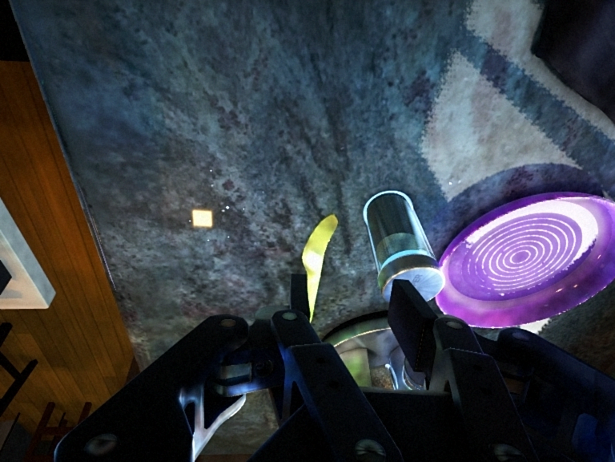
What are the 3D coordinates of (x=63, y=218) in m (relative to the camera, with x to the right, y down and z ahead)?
(-0.936, -0.048, 1.477)

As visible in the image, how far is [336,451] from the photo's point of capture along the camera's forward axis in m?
0.07

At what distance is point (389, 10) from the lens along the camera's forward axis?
0.23 m

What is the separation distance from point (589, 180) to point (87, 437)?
394 millimetres

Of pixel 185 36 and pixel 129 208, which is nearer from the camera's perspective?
pixel 185 36

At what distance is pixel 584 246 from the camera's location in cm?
38.4

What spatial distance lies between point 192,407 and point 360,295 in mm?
342

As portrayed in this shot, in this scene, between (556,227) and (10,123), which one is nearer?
(556,227)

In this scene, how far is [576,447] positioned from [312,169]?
0.24m

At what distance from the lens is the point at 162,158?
296 millimetres

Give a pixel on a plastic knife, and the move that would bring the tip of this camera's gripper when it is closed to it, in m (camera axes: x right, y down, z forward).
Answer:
(325, 226), offset (-0.001, -0.032, 0.179)

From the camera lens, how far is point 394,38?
0.25 metres

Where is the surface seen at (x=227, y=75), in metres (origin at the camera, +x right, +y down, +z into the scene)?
(-0.054, -0.103, 0.257)

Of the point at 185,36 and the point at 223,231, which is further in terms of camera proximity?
the point at 223,231

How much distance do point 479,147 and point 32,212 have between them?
1.64 metres

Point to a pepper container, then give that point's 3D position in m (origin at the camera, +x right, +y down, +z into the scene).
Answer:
[395, 240], at (0.064, 0.007, 0.279)

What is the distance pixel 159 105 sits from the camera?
26.8 cm

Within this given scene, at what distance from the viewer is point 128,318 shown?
0.43 metres

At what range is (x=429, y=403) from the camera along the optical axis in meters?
0.09
